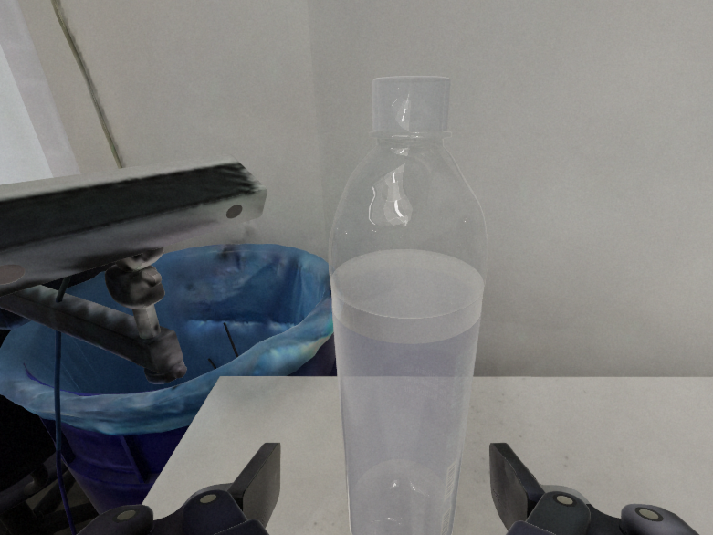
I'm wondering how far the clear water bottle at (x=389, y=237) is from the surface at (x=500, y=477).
It's about 0.095 m.
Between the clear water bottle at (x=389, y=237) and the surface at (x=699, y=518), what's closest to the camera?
The clear water bottle at (x=389, y=237), it seems.
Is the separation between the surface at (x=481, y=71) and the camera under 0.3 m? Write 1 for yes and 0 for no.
0
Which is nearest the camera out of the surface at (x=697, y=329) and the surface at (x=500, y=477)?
The surface at (x=500, y=477) is nearer.
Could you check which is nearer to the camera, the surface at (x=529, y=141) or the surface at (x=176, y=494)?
The surface at (x=176, y=494) is closest.
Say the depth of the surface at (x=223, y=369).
0.464 m or so.
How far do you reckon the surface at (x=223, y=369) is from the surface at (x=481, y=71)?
0.561 m or so.
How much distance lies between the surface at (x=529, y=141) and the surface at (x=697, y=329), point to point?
I'd say 0.323 m.
